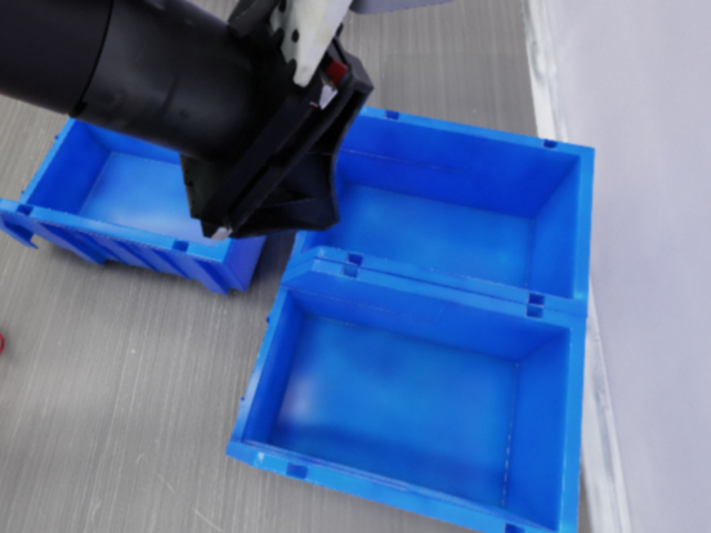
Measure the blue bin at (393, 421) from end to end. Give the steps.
Physical span ≈ 24.1 cm
Endpoints: (260, 346), (580, 438)
Apparent span = √((580 − 260)² + (438 − 346)²) = 333 px
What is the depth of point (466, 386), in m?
0.42
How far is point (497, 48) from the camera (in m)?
0.59
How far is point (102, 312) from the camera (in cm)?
46.3
